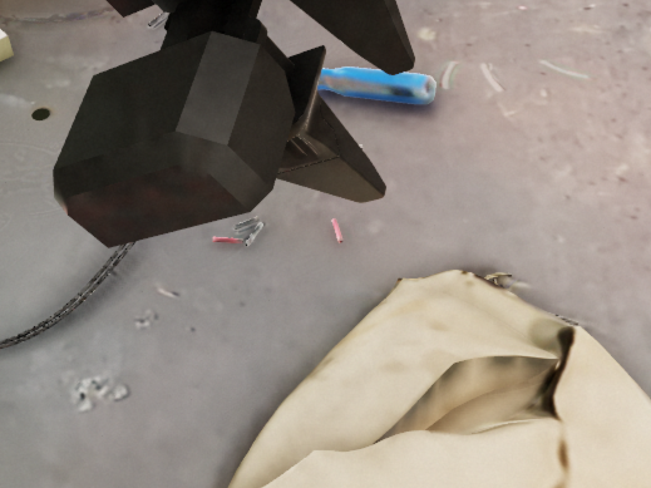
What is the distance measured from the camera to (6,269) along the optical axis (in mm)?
508

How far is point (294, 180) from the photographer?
1.231 feet

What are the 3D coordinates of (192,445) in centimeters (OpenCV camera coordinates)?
(-5.0, 7.6, 44.6)

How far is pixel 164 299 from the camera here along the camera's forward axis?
0.495 meters

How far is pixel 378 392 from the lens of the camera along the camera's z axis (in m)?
0.416

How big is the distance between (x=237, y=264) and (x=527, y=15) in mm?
220

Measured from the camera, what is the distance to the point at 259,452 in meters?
0.405

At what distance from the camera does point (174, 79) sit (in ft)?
0.977

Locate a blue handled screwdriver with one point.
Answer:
(343, 83)

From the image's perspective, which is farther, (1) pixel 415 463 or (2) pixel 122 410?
(2) pixel 122 410

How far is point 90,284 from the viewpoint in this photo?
492 millimetres

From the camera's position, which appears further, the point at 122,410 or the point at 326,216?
the point at 326,216

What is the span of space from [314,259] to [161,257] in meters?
0.066

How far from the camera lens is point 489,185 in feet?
1.751

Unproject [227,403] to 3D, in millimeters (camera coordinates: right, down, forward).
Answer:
(-38, 61, 459)

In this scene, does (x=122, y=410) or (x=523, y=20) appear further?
(x=523, y=20)

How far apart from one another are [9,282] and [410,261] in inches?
6.68

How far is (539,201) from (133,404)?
19.9 centimetres
